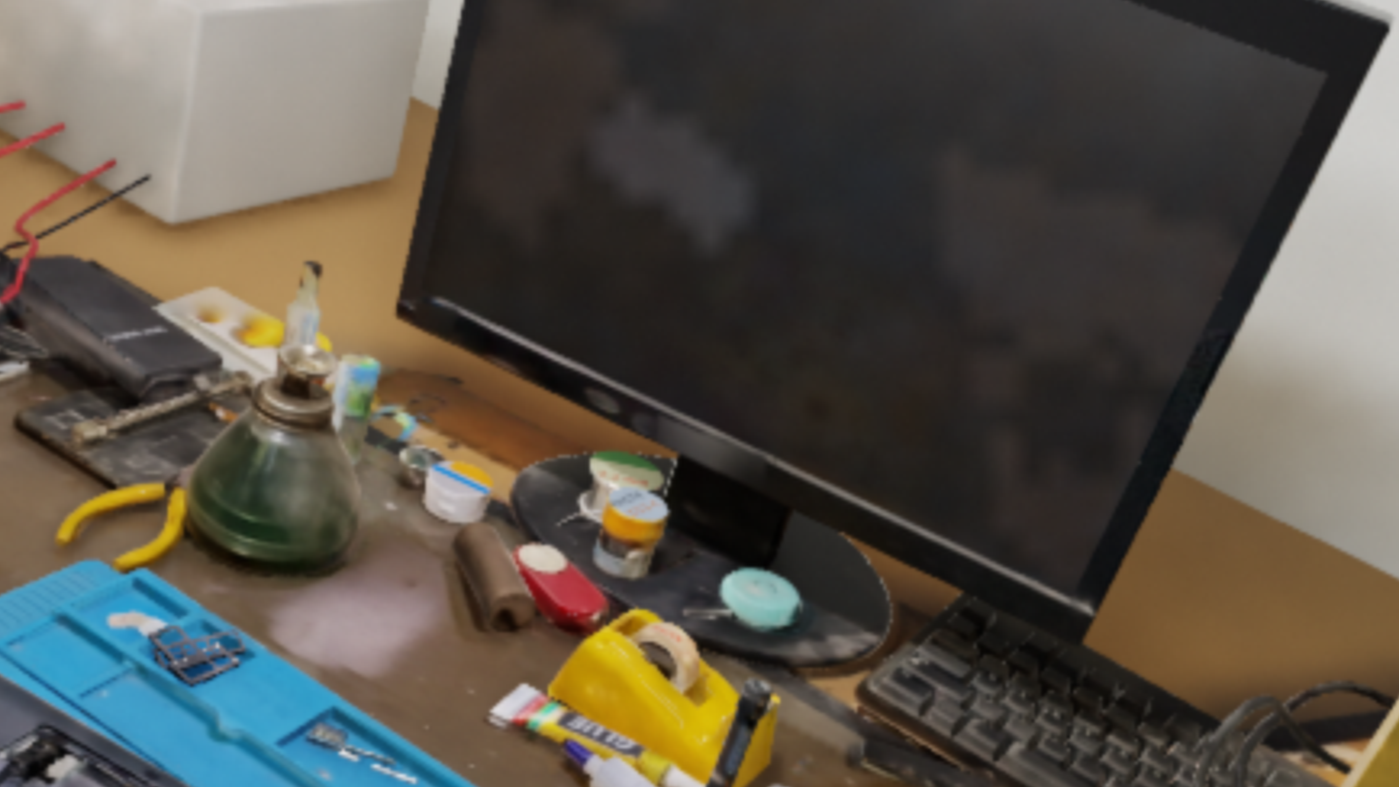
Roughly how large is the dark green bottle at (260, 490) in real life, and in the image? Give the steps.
Actual span ≈ 8.4 cm
Edges: (190, 474), (360, 513)
Apparent span = √((360 − 190)² + (513 − 474)²) = 174 px
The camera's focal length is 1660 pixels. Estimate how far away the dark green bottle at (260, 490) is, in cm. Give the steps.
Distance = focal length × actual span ÷ apparent span = 1660 × 8.4 ÷ 174 = 80.1 cm
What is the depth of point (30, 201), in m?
1.114
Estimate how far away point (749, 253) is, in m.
0.817
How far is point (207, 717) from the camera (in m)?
0.708
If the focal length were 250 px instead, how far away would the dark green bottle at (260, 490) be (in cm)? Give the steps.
Distance = focal length × actual span ÷ apparent span = 250 × 8.4 ÷ 174 = 12.1 cm
